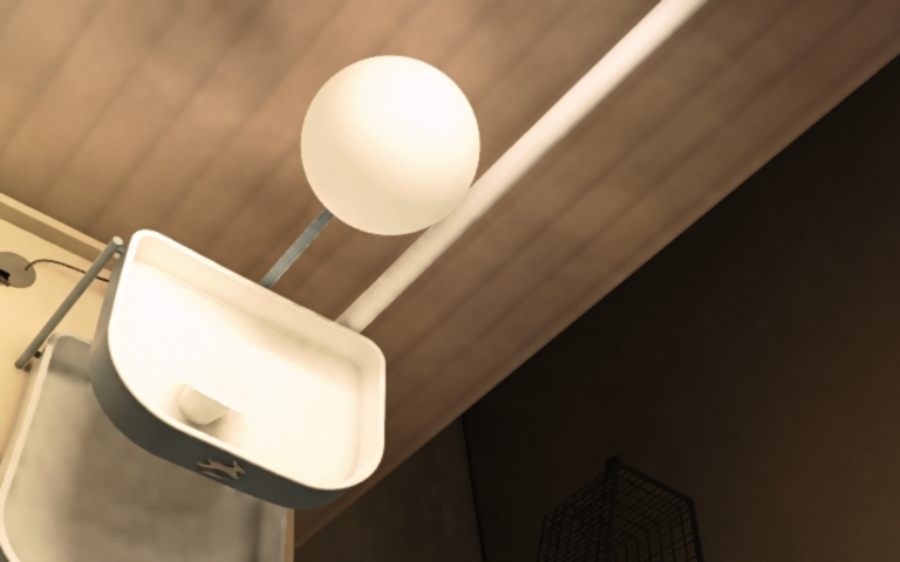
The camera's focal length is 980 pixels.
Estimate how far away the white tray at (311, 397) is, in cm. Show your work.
True size ≈ 34.7 cm
Edges: (113, 304), (384, 440)
Size in the image = √((384 − 113)² + (440 − 304)²) = 303 px
Depth = focal length × true size ÷ size in the image = 980 × 34.7 ÷ 303 = 112.2 cm
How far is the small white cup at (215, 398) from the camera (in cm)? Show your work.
True size ≈ 7.0 cm
Edges: (202, 424), (233, 364)
Size in the image = √((233 − 202)² + (424 − 364)²) = 68 px
Depth = focal length × true size ÷ size in the image = 980 × 7.0 ÷ 68 = 100.9 cm
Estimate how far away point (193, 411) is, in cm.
101.0
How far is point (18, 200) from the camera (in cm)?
132.6
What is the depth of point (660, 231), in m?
1.483
